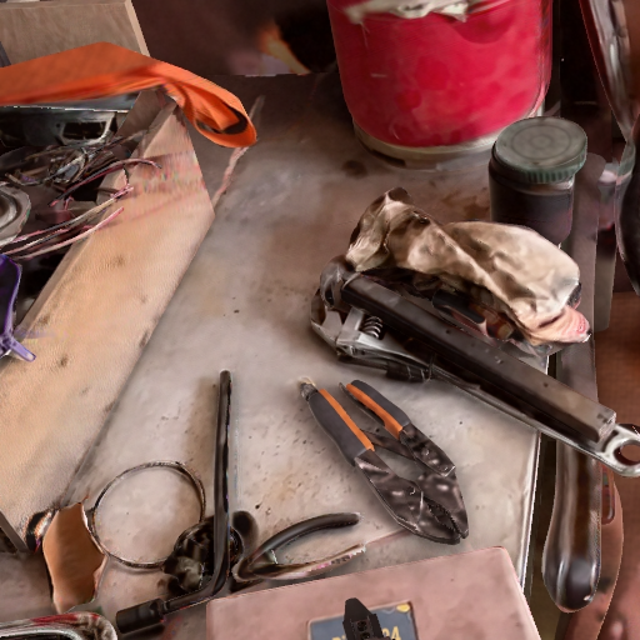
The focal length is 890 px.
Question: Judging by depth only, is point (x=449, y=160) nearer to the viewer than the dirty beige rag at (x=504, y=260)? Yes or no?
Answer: no

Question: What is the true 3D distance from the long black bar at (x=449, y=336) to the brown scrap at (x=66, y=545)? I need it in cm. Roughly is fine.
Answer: Going straight from the long black bar at (x=449, y=336) to the brown scrap at (x=66, y=545) covers 39 centimeters.

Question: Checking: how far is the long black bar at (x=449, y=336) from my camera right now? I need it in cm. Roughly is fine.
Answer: Along the camera's viewing axis, the long black bar at (x=449, y=336) is 84 centimeters out.

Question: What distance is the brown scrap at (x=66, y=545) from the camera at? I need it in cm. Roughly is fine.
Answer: The depth at the brown scrap at (x=66, y=545) is 77 centimeters.

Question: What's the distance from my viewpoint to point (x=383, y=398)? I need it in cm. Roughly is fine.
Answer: The z-distance from the camera to point (x=383, y=398) is 82 centimeters.

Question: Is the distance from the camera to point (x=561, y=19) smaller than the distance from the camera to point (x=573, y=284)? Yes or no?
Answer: no

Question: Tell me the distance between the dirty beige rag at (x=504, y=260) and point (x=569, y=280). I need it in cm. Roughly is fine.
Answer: Taking depth into account, the dirty beige rag at (x=504, y=260) and point (x=569, y=280) are 6 centimeters apart.

